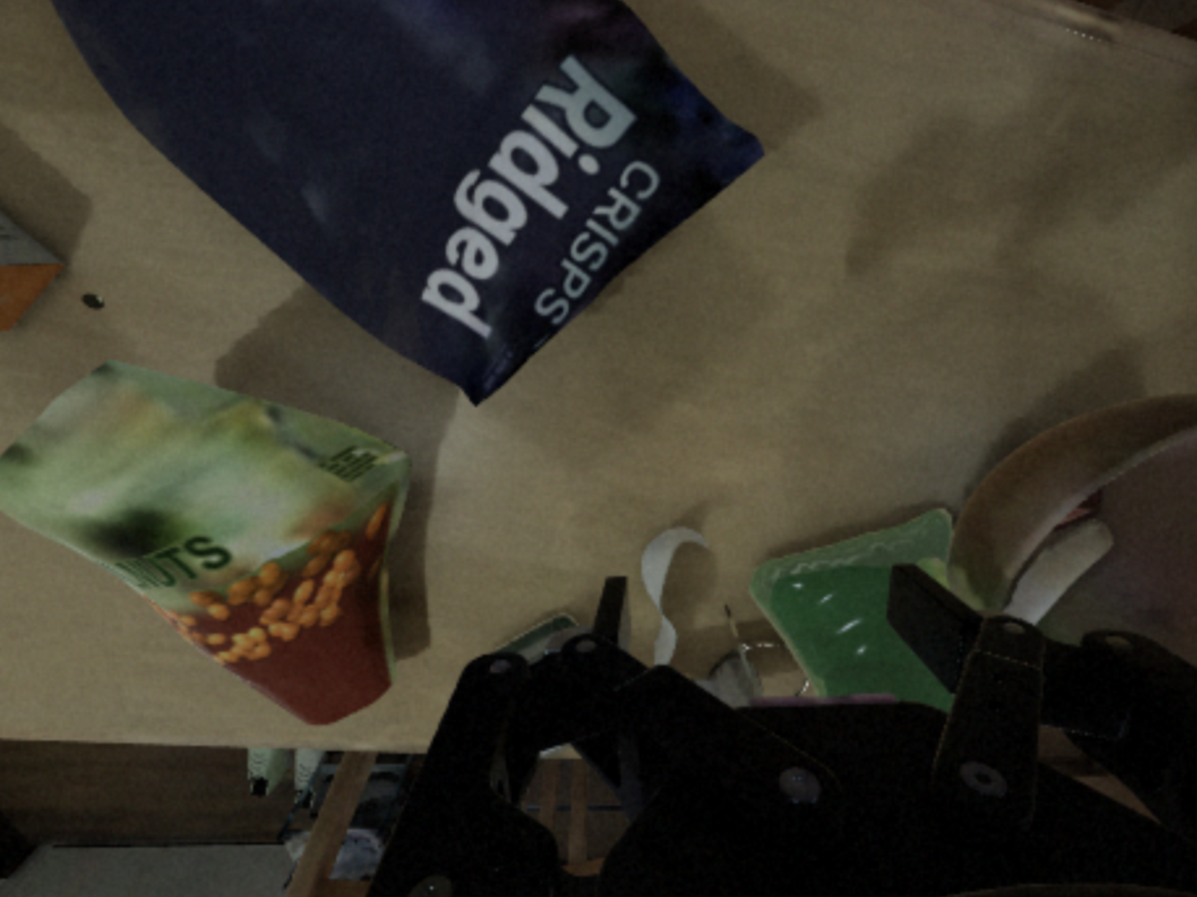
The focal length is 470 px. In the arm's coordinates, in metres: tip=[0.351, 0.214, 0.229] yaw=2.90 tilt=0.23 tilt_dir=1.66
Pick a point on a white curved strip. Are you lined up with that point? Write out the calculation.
White curved strip: pixel (1044, 585)
Where the gripper would land: (675, 394)
Offset right in the picture ≈ 0.350 m
Offset up in the picture ≈ -0.200 m
Picture right, in the arm's axes = (cos(yaw), sin(yaw)) = (cos(2.90), sin(2.90)) = (-0.971, 0.239)
Picture up, in the arm's axes = (-sin(yaw), cos(yaw)) = (-0.239, -0.971)
Move = offset right × picture right + offset up × picture up = 0.350 × (-0.971, 0.239) + (-0.200) × (-0.239, -0.971) = (-0.292, 0.278) m
New position = tip + move = (0.351, 0.214) + (-0.292, 0.278) = (0.059, 0.492) m
Length of the move = √((-0.292)² + 0.278²) = 0.403 m
Lined up (within 0.02 m)? 0.403 ≥ 0.02, so no
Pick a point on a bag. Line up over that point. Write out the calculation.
Bag: pixel (241, 499)
Where the gripper would land: (675, 394)
Offset right in the picture ≈ -0.269 m
Offset up in the picture ≈ -0.016 m
Picture right, in the arm's axes = (cos(yaw), sin(yaw)) = (cos(2.90), sin(2.90)) = (-0.971, 0.239)
Picture up, in the arm's axes = (-sin(yaw), cos(yaw)) = (-0.239, -0.971)
Move = offset right × picture right + offset up × picture up = -0.269 × (-0.971, 0.239) + (-0.016) × (-0.239, -0.971) = (0.265, -0.049) m
New position = tip + move = (0.351, 0.214) + (0.265, -0.049) = (0.616, 0.165) m
Length of the move = √(0.265² + (-0.049)²) = 0.269 m
Lined up before moving (within 0.02 m)? 0.269 ≥ 0.02, so no
